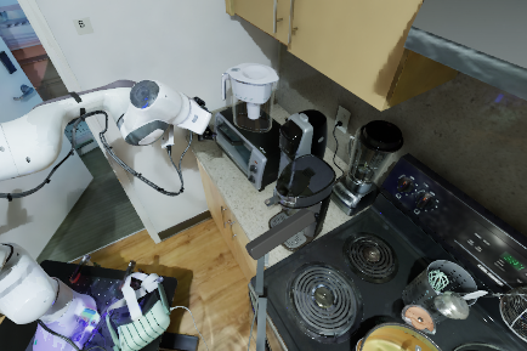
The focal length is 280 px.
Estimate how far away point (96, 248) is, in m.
2.030
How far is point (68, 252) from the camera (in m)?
2.018
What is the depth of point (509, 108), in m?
0.707
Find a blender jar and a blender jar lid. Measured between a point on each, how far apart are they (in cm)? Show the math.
Blender jar: pixel (364, 163), depth ≈ 99.9 cm
Blender jar lid: pixel (390, 134), depth ≈ 94.1 cm
Difference across the image ≈ 11.7 cm
Depth difference = 99.9 - 94.1 = 5.8 cm
Straight-line distance = sqrt(difference across the image^2 + depth difference^2) = sqrt(11.7^2 + 5.8^2) = 13.1 cm
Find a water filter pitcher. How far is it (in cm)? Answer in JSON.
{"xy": [258, 100], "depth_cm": 107.9}
